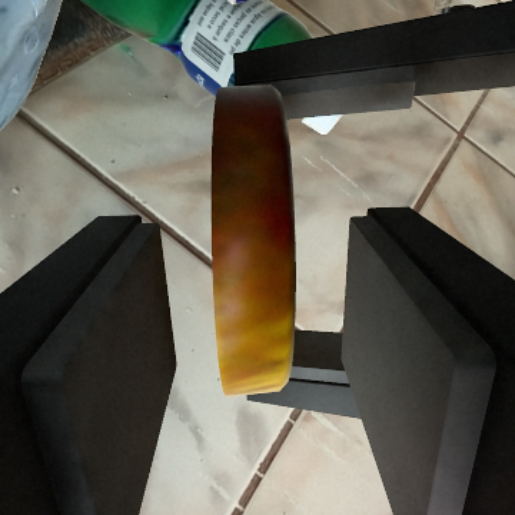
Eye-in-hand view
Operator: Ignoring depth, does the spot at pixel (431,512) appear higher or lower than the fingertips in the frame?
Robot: lower
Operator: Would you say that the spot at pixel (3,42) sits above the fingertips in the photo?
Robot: yes
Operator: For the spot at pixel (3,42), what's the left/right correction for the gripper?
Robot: left: 0.123 m
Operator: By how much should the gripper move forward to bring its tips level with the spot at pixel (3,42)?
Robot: 0.176 m
